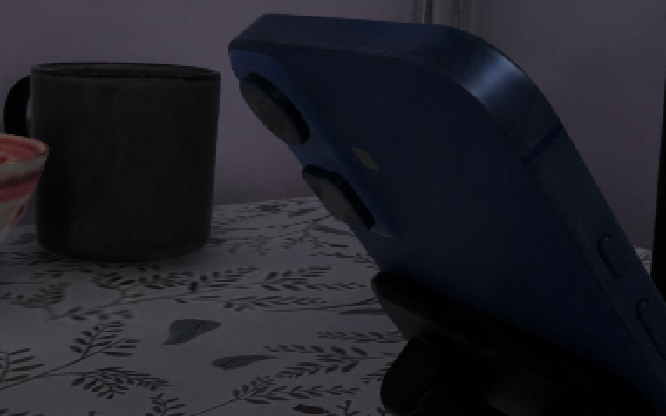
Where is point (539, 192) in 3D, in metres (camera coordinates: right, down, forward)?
(0.024, -0.002, 0.121)

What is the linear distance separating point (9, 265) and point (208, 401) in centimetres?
18.8

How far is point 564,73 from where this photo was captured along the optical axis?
2.202 feet

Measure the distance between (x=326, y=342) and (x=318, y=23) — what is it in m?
0.259

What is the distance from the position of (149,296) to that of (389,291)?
271mm

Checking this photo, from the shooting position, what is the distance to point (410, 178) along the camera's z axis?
0.149 m

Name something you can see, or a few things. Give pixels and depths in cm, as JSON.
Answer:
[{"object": "blue phone", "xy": [509, 180], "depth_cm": 12.4}]

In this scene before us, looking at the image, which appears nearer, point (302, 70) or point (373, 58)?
point (373, 58)

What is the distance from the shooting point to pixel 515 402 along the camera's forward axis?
0.177 meters

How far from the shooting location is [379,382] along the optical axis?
0.356m

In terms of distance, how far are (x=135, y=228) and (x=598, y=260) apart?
0.377 m

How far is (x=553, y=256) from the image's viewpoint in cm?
13.2

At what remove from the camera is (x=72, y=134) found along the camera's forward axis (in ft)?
1.554

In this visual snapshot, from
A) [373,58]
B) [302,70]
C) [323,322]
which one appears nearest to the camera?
[373,58]

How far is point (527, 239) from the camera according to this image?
5.26 inches

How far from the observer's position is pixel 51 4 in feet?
1.900

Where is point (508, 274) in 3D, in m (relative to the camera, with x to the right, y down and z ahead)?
(0.025, 0.009, 0.148)
